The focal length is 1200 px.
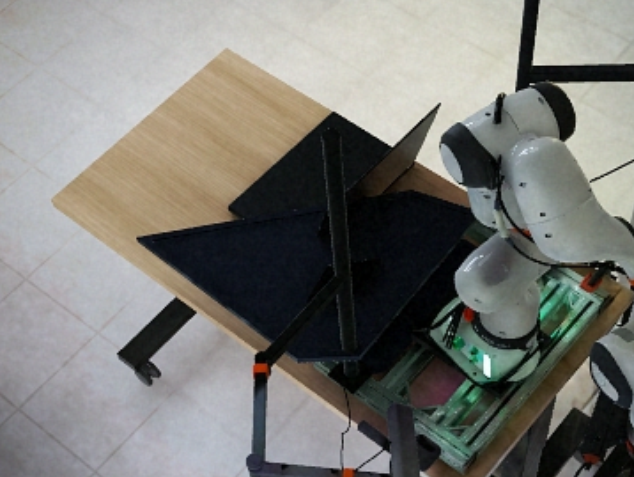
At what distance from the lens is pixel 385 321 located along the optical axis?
236.2 cm

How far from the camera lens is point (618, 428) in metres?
1.889

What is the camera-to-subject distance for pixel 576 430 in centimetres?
302.1

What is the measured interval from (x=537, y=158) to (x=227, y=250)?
0.895 metres

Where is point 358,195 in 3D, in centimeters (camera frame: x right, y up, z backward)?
(8.8, 9.0, -252.6)

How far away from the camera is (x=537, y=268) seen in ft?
6.883

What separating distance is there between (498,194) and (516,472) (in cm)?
104.8

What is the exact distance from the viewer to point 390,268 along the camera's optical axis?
2440 mm

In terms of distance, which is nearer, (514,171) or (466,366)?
(514,171)

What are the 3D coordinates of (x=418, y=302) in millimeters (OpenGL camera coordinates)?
(210, -131, -2456)

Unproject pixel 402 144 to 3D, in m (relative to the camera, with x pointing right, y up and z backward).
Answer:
(0.180, 0.197, -2.518)

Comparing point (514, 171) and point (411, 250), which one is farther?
point (411, 250)

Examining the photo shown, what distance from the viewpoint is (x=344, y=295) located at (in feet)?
7.087

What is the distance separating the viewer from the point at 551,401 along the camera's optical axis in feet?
8.145

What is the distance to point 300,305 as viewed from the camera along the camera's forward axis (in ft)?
7.869

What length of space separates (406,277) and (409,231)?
0.115 m

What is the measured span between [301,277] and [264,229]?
5.76 inches

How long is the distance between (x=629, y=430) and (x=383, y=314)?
2.115ft

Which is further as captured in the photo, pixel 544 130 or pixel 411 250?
pixel 411 250

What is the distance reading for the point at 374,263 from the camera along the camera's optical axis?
7.923 ft

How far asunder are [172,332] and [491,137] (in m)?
1.664
